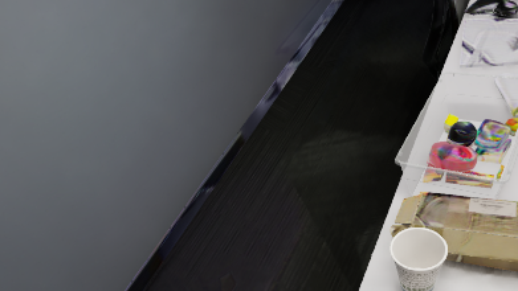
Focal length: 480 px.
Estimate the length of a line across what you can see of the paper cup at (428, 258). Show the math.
True span: about 8.3 cm
Opposite edges: (396, 269), (447, 253)
Span in pixels = sqrt((447 - 396)^2 + (269 - 253)^2) = 53 px
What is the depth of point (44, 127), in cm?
146.7
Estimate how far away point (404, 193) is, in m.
1.030
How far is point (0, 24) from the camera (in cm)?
129.8
